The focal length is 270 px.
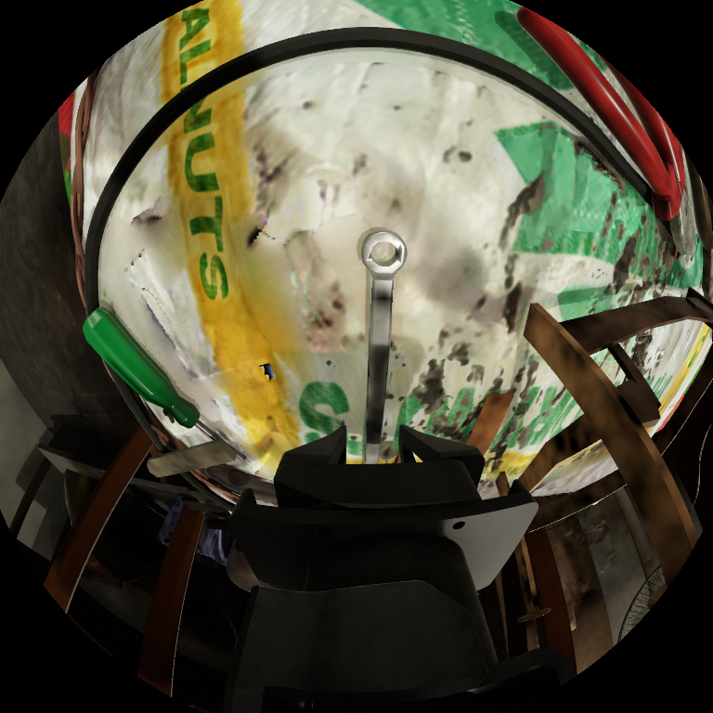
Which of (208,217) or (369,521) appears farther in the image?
(208,217)

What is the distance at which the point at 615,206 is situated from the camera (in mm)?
78

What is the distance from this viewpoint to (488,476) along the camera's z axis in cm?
21.7

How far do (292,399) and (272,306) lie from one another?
0.196 feet

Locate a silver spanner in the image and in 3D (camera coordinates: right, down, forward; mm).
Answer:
(375, 420), at (11, 38, 155)

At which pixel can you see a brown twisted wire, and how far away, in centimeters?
(80, 282), 9.6 centimeters

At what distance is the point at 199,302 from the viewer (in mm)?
116

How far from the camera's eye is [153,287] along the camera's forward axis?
0.361 ft

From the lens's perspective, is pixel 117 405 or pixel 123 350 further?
pixel 117 405

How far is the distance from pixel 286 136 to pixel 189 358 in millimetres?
128

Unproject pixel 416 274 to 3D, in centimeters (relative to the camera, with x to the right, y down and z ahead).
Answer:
(2.6, -3.5, 11.0)

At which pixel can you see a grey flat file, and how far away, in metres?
[213,450], 0.158 metres

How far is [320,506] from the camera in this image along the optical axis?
0.08 m

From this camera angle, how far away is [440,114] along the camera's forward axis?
0.07m

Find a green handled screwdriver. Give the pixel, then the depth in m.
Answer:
[142,381], 0.124 m

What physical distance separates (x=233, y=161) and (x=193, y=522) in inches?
26.27

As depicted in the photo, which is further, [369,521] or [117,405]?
[117,405]

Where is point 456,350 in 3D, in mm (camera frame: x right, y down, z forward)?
(52, -3, 134)

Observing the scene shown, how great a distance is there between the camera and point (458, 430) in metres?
0.17

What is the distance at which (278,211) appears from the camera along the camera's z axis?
0.09 metres

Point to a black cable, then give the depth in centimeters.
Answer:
(100, 213), 7.4 centimeters

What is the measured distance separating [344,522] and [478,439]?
0.440 feet
